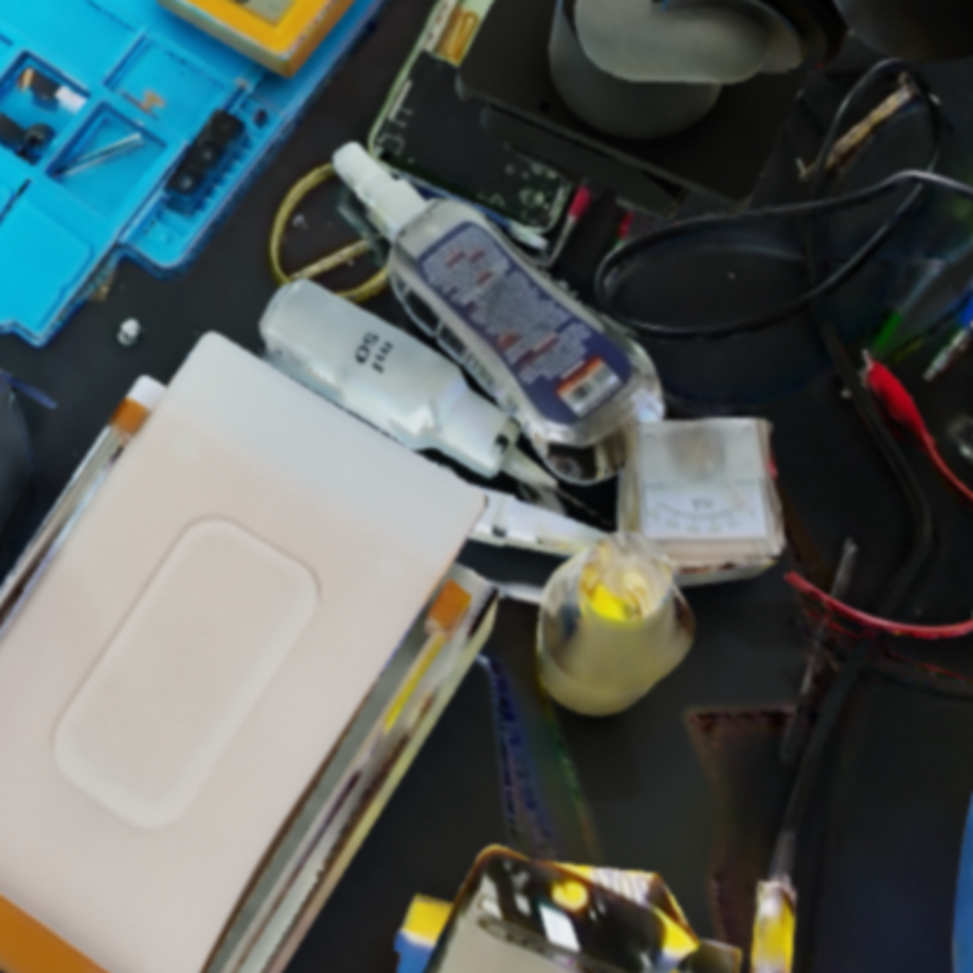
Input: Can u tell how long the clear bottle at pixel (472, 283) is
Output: 11.2 cm
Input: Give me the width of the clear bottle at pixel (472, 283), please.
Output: 4.7 cm
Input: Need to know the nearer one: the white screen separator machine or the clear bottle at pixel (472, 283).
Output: the white screen separator machine
